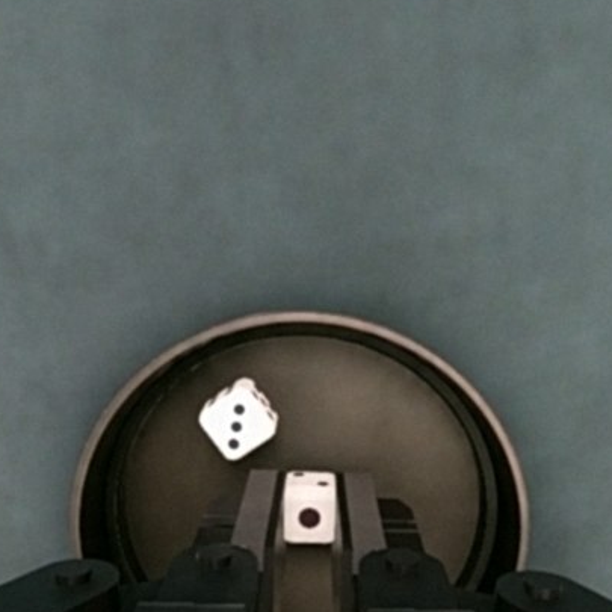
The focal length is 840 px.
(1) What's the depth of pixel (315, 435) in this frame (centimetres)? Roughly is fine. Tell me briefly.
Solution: Depth: 16 cm.
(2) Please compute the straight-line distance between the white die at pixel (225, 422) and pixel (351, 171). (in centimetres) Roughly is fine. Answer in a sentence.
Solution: It comes to 5 cm.
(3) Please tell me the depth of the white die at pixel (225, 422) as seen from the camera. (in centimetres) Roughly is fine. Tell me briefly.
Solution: About 15 cm.
